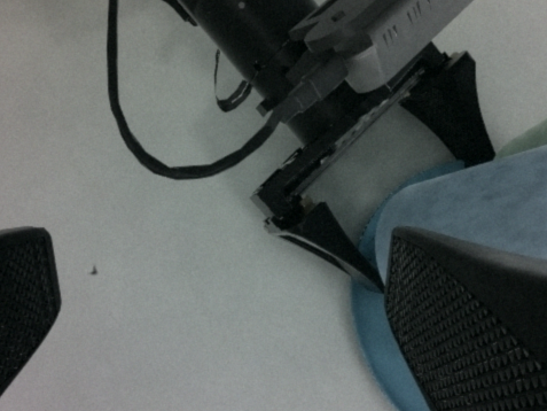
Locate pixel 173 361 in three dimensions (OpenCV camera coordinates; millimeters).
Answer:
(-59, 92, 252)

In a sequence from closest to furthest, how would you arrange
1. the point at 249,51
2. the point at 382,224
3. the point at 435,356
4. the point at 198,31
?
the point at 435,356
the point at 382,224
the point at 249,51
the point at 198,31

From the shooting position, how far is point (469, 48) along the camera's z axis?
1.078 ft

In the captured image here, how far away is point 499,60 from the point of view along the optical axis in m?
0.326

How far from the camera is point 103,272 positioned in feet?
0.876

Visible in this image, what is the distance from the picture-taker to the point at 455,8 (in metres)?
0.189

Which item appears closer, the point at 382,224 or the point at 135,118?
the point at 382,224

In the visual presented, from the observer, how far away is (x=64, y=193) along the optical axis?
0.928 ft

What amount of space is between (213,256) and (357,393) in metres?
0.117

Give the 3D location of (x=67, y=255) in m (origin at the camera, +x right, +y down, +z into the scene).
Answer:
(-0.131, 0.032, 0.270)

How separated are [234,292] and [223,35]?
148 millimetres

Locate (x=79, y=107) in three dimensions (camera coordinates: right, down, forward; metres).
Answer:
(-0.137, -0.069, 0.304)

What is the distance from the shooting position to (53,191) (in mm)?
283

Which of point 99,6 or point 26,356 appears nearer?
point 26,356

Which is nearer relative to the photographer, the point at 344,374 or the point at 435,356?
the point at 435,356

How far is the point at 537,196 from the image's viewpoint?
13.9 centimetres

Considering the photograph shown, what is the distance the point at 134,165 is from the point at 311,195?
0.120m

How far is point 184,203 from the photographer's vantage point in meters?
0.283

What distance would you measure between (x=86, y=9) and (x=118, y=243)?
7.41 inches

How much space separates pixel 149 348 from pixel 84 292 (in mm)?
54

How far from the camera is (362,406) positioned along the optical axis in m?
0.247

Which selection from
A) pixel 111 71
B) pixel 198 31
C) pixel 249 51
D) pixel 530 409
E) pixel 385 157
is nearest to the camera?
pixel 530 409

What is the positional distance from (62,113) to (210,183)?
0.387 feet
